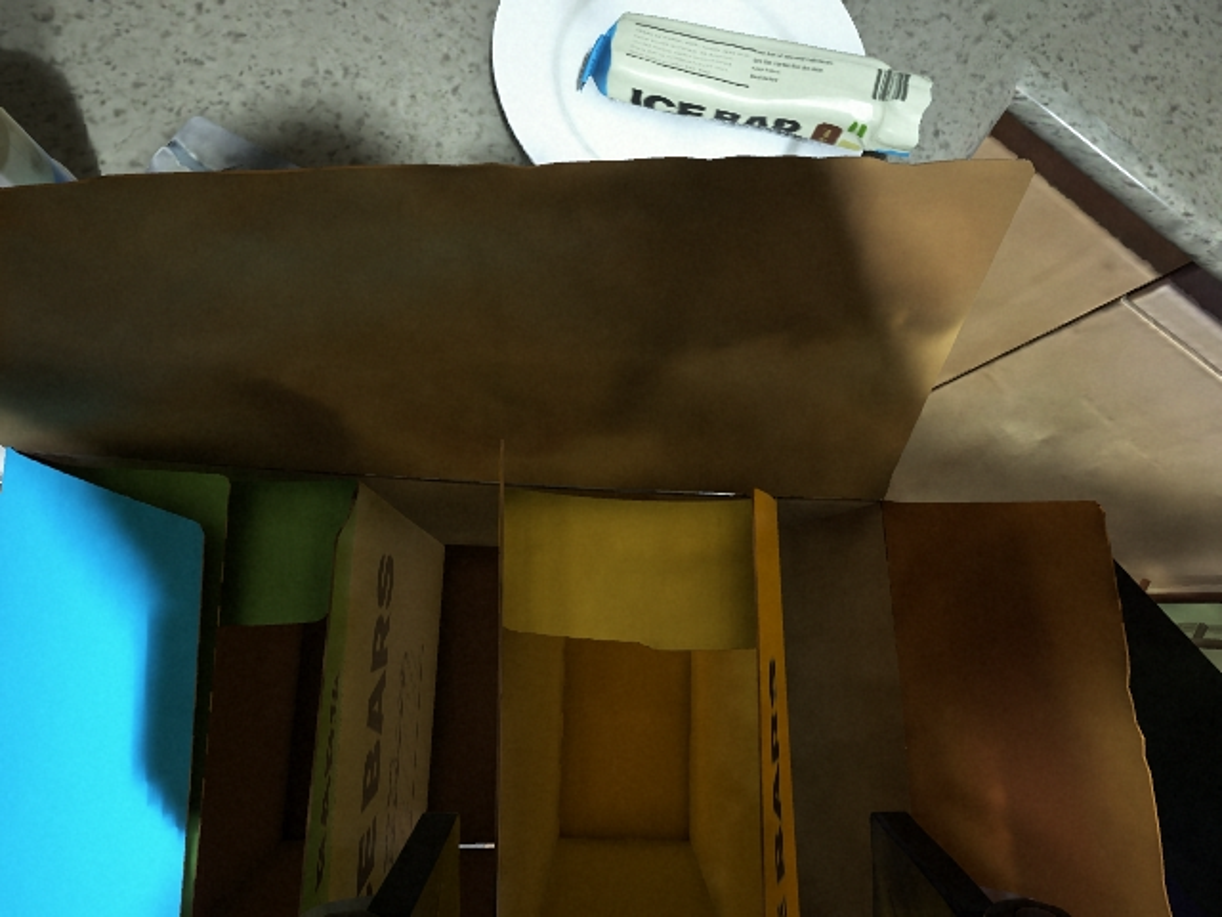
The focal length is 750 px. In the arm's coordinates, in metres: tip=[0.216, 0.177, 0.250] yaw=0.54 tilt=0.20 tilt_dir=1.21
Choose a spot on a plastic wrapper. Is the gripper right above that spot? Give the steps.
Plastic wrapper: at (697, 81)
Where the gripper would land: (561, 704)
Offset right in the picture ≈ 0.068 m
Offset up in the picture ≈ 0.324 m
Picture right, in the arm's axes = (cos(yaw), sin(yaw)) = (cos(0.54), sin(0.54)) = (0.858, 0.514)
Picture up, in the arm's axes = (-sin(yaw), cos(yaw)) = (-0.514, 0.858)
Move = offset right × picture right + offset up × picture up = 0.068 × (0.858, 0.514) + 0.324 × (-0.514, 0.858) = (-0.108, 0.313) m
Target = tip + move = (0.216, 0.177) + (-0.108, 0.313) = (0.108, 0.490) m
Distance to move = √((-0.108)² + 0.313²) = 0.331 m
Lined up (within 0.02 m)? 0.331 ≥ 0.02, so no
